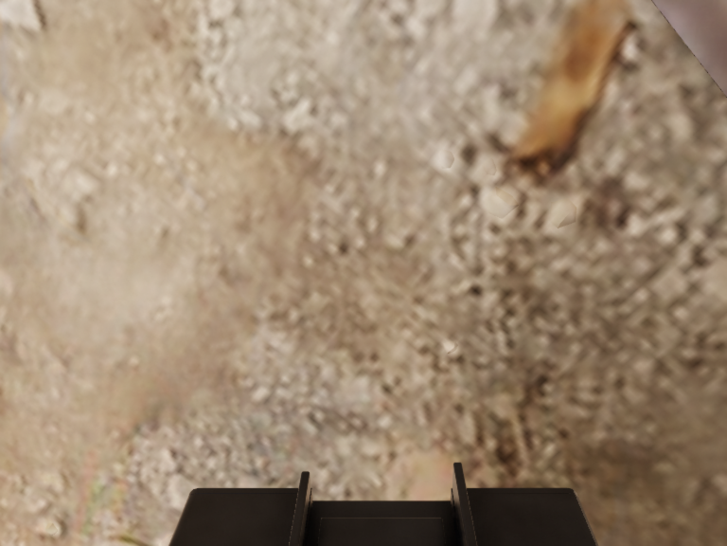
1. Can you tell how far the spot at pixel 289,507 is from the camera, in millimeters? Leave out the unit.
99
2. What is the distance between the spot at pixel 289,507 and the spot at pixel 516,491, measured point to point, in millimeters? Leave out the unit.
37
3. Depth reading at the spot at pixel 699,33, in millimeters? Leave out the unit.
121
4. Tell me how far into the scene the spot at pixel 200,531 sits, measured from the camera. [millimeters] Leave out the unit.
95
5. distance from camera to the spot at pixel 191,536, in millimeters? Leave out the unit.
94
6. From the camera, how far is the spot at pixel 516,491, in millimeters? Leave out the unit.
101
7. the depth at the spot at pixel 289,513, in millimeters? Leave out the unit.
98
